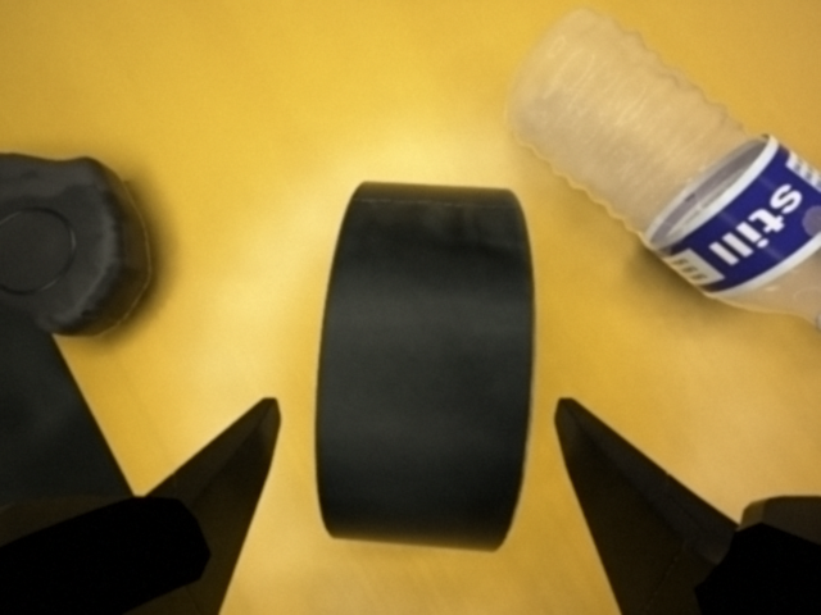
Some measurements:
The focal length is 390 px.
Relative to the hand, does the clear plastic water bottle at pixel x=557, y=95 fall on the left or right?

right

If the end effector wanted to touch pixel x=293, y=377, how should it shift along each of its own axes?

67 millimetres to the left / 49 millimetres down / 76 millimetres forward

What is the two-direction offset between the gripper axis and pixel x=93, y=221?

159 millimetres to the left / 32 millimetres up

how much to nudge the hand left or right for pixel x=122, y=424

161 millimetres to the left

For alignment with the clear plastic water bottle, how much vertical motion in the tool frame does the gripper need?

86 millimetres up

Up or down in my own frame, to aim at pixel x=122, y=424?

down

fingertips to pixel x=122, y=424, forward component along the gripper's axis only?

approx. 64 millimetres

